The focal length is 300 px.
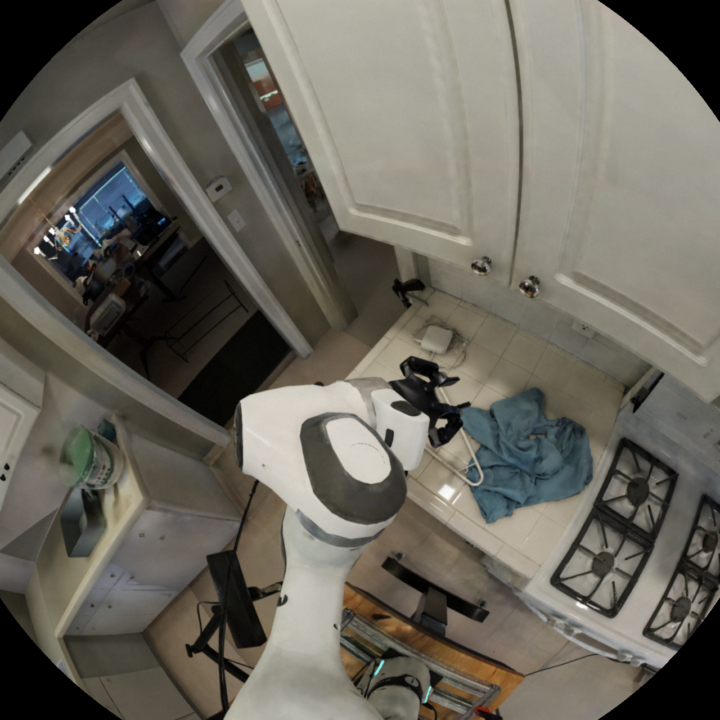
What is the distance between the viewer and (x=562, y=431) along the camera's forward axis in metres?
0.65

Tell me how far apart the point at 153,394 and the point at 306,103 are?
5.292 feet

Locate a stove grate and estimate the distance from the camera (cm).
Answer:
(568, 592), 44.0 cm

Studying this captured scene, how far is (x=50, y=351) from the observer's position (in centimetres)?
83.1

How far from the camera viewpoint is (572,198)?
0.726 feet

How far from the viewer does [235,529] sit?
4.908 feet

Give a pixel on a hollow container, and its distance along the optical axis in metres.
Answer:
(81, 517), 0.929 metres

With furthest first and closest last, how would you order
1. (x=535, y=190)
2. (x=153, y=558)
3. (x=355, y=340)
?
(x=355, y=340) → (x=153, y=558) → (x=535, y=190)

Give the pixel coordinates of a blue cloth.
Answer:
(506, 484)

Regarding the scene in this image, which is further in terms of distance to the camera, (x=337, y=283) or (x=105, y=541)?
(x=337, y=283)

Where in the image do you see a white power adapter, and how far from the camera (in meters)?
[433, 342], 0.889 meters

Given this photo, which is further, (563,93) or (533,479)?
(533,479)

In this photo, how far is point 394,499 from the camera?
0.21 meters

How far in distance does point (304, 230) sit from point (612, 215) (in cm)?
159.0

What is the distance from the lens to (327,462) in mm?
212

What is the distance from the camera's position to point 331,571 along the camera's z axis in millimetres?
242

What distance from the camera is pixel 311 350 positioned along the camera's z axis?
2230 mm

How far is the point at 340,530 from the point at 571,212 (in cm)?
37.8

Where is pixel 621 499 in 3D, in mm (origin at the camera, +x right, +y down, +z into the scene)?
(726, 386, 531)

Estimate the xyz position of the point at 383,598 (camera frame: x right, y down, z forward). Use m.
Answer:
(0.126, 1.291, 1.242)

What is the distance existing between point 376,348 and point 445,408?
57.8 centimetres

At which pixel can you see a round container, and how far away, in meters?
[84,463], 0.804 meters
